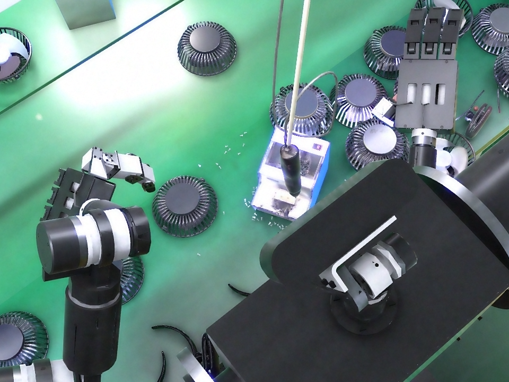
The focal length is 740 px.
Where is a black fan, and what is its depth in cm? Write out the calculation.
Position in the image: (8, 59)
Endpoints: (8, 27), (8, 82)
Apparent size = 82 − 27 = 55 px
Physical size ≈ 13.3 cm
Distance = focal length × physical size ÷ apparent size = 740 × 13.3 ÷ 55 = 178.9 cm
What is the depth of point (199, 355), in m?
1.50
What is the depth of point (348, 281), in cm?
65.6
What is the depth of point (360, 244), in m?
0.65
